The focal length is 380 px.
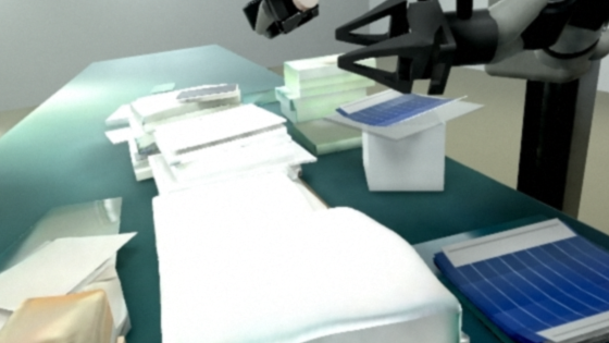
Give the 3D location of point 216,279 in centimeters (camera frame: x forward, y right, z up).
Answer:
(35.4, -8.5, -9.6)

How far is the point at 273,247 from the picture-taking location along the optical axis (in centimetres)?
39.0

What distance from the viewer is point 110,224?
2.215 ft

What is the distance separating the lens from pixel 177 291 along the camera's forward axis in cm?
34.9

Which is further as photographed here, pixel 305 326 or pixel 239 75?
pixel 239 75

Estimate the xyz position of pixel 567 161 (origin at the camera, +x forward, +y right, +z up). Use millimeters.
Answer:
(1011, 587, 38)

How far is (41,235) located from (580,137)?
3.908 feet

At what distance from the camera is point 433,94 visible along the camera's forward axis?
40.3cm

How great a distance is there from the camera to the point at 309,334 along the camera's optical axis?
1.042 feet

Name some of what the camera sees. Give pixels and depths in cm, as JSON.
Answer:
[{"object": "solar cell panel", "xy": [597, 293], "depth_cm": 51.2}, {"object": "dark phone", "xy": [202, 95], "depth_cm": 85.1}]

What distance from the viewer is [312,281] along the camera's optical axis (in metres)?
0.36

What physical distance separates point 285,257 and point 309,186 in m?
0.40

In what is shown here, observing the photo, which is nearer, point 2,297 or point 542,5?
point 542,5

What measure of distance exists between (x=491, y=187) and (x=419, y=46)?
475mm

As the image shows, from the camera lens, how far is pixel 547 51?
0.58 metres

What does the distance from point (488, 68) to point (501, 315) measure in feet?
2.03

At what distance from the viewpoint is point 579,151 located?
1.03m

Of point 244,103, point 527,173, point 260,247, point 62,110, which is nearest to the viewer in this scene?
point 260,247
